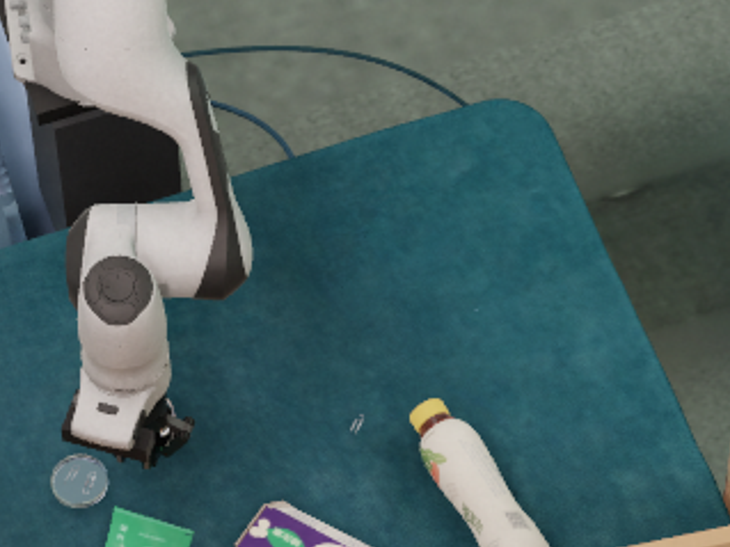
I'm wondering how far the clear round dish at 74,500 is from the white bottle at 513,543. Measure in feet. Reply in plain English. A string stretched from the white bottle at 513,543 to the clear round dish at 74,500 would measure 1.6 ft.
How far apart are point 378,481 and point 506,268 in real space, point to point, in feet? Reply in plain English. A string stretched from point 378,481 to point 506,268 would measure 1.0 ft.
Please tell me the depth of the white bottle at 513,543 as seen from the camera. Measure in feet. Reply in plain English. The distance from the camera to the white bottle at 513,543 is 14.6 ft.
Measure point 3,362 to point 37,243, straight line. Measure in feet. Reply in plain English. Measured point to point, point 3,362 and point 37,243 are 0.5 ft apart.
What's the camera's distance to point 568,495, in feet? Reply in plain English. The distance from the camera to point 568,495 comes out to 15.0 ft.
